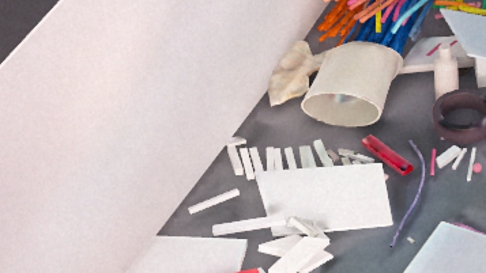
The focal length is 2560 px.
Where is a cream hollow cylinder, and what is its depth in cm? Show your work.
Location: (331, 99)
Edges: (334, 124), (370, 42)
Span in pixels = √((370 - 334)² + (124 - 42)²) = 90 px
Real span ≈ 13.7 cm
Distance = focal length · real span / span in pixels = 2560 · 13.7 / 90 = 389.7 cm
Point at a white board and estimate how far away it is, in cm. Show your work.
Location: (357, 189)
Edges: (264, 204), (386, 192)
Span in pixels = √((386 - 264)² + (204 - 192)²) = 123 px
Real span ≈ 17.4 cm
Distance = focal length · real span / span in pixels = 2560 · 17.4 / 123 = 362.1 cm
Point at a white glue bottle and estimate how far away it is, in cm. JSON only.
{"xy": [448, 75], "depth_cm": 374.3}
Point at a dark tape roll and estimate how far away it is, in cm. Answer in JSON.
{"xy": [454, 103], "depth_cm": 376.7}
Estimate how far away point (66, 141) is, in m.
3.41
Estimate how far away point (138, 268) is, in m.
3.55
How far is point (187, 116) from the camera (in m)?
3.64
